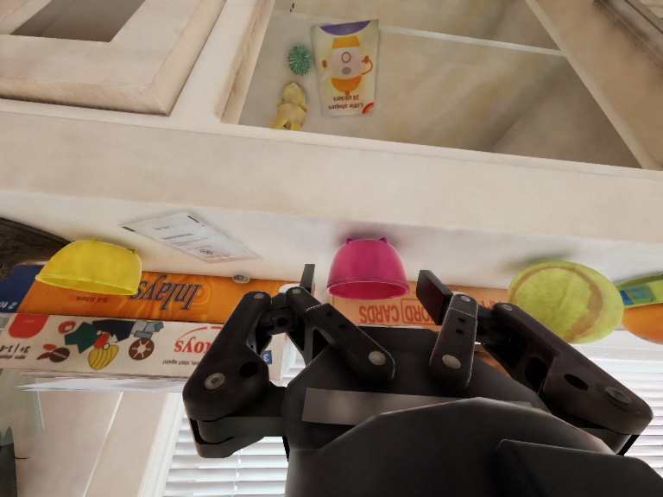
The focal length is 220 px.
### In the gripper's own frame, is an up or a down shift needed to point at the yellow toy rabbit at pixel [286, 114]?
up

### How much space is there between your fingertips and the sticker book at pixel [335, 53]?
40.5cm

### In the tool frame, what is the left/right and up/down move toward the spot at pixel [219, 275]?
left by 15.6cm, down by 4.1cm

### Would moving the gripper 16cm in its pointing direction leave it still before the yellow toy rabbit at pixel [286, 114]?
yes

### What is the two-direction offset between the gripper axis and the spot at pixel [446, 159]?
right by 6.1cm, up by 8.4cm

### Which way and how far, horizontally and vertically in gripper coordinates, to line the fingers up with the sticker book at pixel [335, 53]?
left by 1.7cm, up by 26.1cm

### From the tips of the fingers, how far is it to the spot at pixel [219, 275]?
18.0cm

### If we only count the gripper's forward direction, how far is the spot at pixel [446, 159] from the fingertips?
2.2cm

